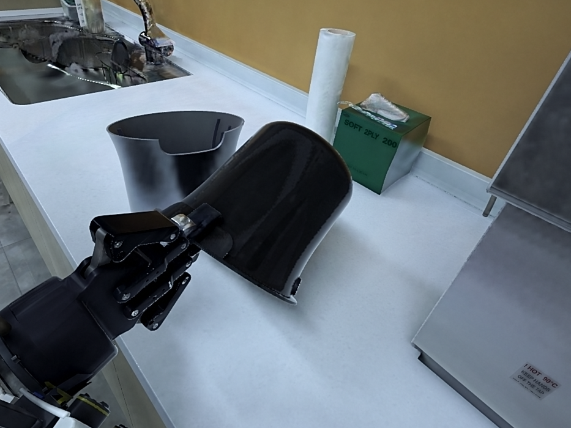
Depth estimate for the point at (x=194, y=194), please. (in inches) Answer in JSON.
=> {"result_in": 13.6}
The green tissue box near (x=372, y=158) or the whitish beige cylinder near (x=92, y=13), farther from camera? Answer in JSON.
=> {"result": "whitish beige cylinder"}
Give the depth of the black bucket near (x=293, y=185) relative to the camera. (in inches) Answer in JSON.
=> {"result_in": 13.3}
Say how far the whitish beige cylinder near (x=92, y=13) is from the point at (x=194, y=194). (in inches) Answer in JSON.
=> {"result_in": 50.3}
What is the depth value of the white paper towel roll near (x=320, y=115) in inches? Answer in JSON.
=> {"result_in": 28.2}
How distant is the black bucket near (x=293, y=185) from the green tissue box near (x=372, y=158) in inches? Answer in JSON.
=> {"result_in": 13.3}
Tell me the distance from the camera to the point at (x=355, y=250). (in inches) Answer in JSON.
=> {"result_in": 21.3}
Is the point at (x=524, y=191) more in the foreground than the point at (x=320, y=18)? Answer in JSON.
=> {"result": true}
